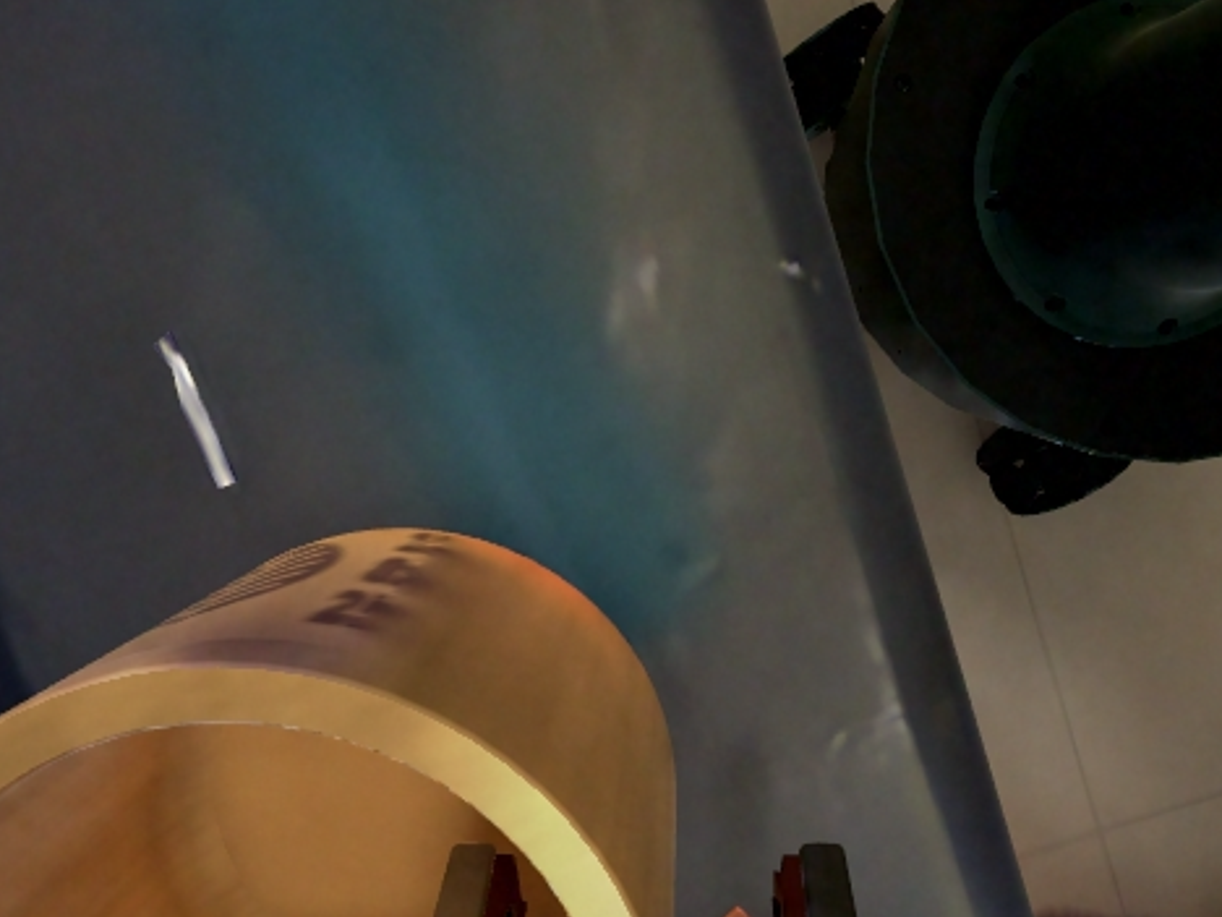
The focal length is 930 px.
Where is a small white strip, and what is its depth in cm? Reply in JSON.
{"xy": [202, 429], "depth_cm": 14.8}
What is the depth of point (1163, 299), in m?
0.642
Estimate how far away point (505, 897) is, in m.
0.107
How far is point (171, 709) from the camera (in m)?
0.089
